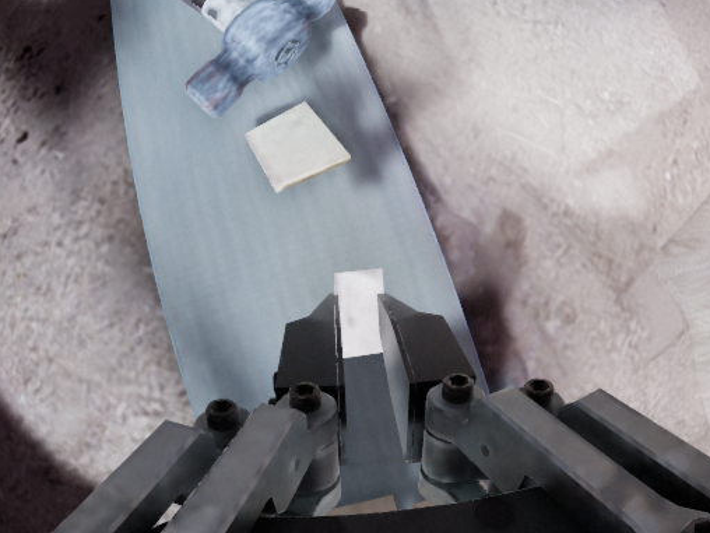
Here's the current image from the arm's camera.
Operator: How far does the ball peen hammer at <259, 49> sit to either side of the jaws (cm)?
Robot: It comes to 4.1 cm left.
Operator: What left-right shift would put the TCP in line with the small cream square slab at <284, 148> (cm)?
Robot: Close to 2.8 cm left.
Operator: how far till the fingertips are even with the small cream square slab at <284, 148>
I need it in cm.
Robot: 7.9 cm along the approach axis.
Operator: What's the along-axis gap between the gripper tips and the ball peen hammer at <259, 49> (cm)?
Robot: The ball peen hammer at <259, 49>: 8.5 cm.
